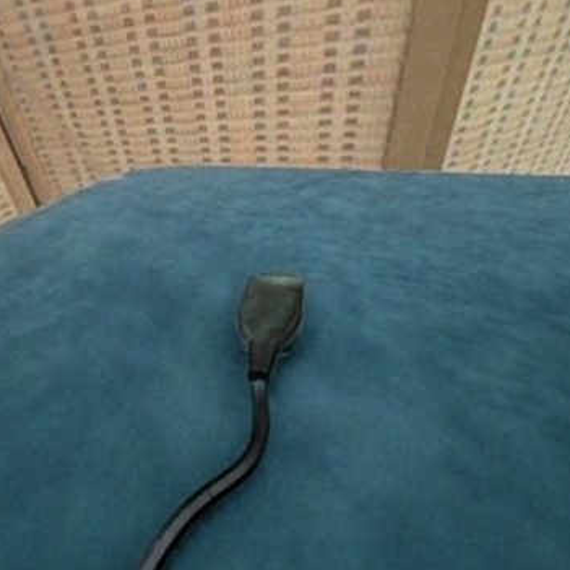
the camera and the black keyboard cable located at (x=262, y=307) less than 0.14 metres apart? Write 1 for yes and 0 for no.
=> 1
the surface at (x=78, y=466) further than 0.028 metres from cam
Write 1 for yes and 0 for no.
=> 1
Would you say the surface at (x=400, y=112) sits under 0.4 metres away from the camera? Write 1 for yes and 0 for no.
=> 1
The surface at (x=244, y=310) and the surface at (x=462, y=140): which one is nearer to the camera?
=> the surface at (x=244, y=310)
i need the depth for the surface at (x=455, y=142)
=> 0.358 metres
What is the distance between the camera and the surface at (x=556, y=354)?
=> 0.085 metres
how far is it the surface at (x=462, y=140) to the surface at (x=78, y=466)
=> 0.408 metres
